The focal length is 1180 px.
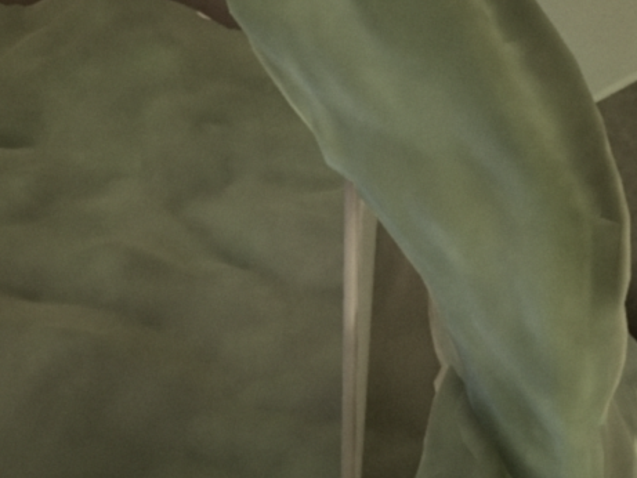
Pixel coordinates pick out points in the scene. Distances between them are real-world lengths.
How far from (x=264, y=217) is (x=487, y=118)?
0.627 feet

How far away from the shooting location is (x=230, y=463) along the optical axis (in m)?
0.227

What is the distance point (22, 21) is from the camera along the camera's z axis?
0.394 meters

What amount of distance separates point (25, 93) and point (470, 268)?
0.828ft

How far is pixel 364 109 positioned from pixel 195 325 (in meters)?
0.142

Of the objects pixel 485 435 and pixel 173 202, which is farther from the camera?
pixel 173 202

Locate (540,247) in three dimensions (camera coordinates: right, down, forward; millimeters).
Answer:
(23, 1, 122)

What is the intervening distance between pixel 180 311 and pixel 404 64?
15.5cm

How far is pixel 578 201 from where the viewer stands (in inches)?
4.58

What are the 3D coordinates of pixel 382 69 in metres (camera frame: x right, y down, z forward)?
(0.007, -0.018, 0.126)

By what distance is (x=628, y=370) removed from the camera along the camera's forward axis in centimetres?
18.2

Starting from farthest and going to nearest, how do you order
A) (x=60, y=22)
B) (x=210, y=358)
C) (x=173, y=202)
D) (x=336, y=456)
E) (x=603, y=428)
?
(x=60, y=22)
(x=173, y=202)
(x=210, y=358)
(x=336, y=456)
(x=603, y=428)

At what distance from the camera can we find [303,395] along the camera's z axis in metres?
0.240

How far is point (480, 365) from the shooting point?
144 mm

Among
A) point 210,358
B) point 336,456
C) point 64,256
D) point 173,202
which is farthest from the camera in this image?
point 173,202

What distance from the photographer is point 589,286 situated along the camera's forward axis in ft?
0.402

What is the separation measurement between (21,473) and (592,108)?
0.140 m

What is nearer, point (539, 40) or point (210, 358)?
point (539, 40)

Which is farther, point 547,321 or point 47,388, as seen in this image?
point 47,388

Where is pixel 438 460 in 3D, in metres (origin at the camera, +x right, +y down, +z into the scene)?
(0.015, 0.028, 0.148)

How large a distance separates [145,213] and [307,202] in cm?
4.3

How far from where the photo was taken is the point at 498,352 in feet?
0.456

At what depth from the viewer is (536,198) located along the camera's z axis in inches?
4.69
